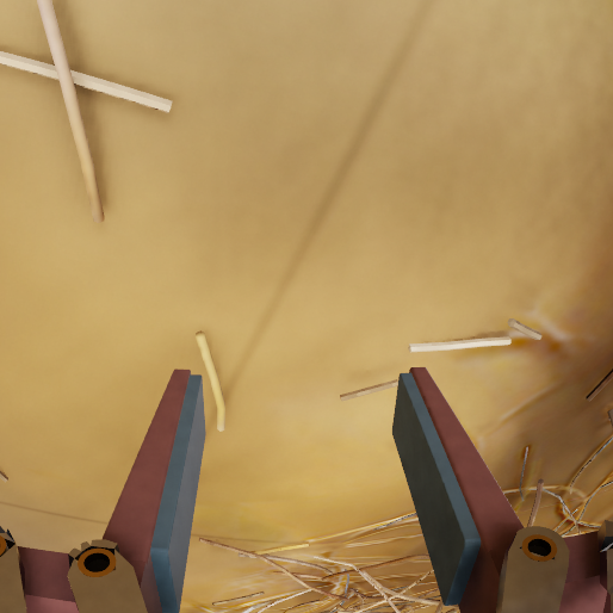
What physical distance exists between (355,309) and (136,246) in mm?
76

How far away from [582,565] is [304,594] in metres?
0.42

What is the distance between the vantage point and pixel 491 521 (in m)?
0.09

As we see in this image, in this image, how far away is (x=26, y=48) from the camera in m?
0.11

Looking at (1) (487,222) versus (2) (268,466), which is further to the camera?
(2) (268,466)

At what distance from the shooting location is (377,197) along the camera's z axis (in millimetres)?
160

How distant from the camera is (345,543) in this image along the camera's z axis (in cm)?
35.9

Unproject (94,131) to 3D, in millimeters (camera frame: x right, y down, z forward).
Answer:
(-55, -44, 134)

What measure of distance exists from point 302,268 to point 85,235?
0.221 ft

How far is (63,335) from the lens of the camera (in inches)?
7.35

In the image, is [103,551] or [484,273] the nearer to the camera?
[103,551]

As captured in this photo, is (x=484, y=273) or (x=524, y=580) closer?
(x=524, y=580)

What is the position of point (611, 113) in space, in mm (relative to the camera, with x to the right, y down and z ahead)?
(93, -55, 147)

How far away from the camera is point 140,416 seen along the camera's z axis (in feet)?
0.74

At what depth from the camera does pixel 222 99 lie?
132mm

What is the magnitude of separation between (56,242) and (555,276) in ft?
0.56

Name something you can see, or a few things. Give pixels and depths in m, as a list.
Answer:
- straw offcut [54, 49]: 0.108 m

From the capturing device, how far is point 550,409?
26.5 centimetres
